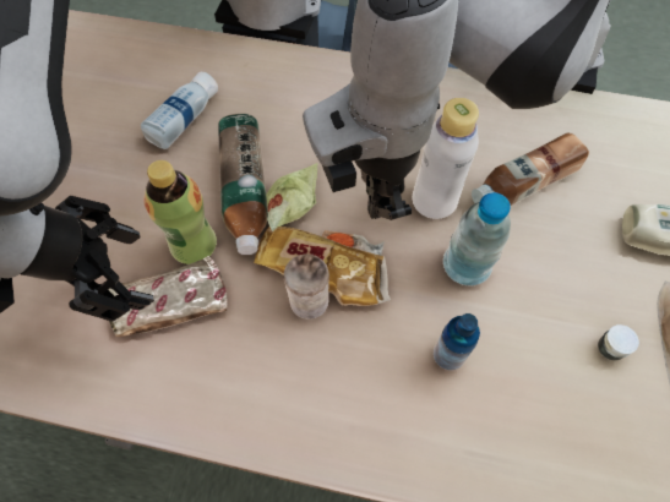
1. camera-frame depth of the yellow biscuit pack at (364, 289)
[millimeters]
752mm
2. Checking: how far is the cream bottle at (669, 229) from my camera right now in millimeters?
780mm
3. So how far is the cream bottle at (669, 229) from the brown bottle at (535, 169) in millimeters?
192mm
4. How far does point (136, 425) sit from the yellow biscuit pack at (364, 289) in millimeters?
333mm
